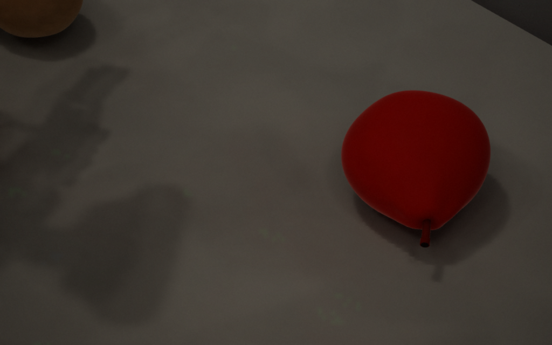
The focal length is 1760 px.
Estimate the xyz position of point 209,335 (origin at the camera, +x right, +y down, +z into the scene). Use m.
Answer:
(-0.036, 0.089, 0.966)

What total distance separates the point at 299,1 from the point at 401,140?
0.744ft

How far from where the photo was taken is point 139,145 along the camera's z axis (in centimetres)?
108.5

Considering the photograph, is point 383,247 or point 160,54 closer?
point 383,247

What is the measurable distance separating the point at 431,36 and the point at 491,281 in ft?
0.753

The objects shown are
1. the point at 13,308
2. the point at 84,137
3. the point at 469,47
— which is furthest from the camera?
the point at 469,47

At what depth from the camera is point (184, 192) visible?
1.053 m

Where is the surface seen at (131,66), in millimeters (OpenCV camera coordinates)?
(-94, -69, 1144)

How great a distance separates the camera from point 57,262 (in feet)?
3.305

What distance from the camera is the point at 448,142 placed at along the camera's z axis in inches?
39.46

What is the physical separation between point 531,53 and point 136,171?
280 mm

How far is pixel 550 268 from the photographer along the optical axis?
3.309 feet

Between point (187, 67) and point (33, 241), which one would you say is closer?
point (33, 241)

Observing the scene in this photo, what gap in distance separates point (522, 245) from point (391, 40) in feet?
0.675

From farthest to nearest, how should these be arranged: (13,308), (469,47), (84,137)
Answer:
1. (469,47)
2. (84,137)
3. (13,308)

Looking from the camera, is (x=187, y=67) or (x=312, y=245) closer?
(x=312, y=245)

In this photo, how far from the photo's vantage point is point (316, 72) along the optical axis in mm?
1141

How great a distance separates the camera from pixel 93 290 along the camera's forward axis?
0.991 meters

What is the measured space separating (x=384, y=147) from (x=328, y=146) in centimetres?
8.7

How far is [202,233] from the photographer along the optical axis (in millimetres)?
1027

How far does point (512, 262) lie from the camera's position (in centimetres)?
101.2

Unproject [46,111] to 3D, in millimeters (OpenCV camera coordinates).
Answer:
(-144, -38, 1108)

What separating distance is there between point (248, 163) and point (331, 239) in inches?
3.27
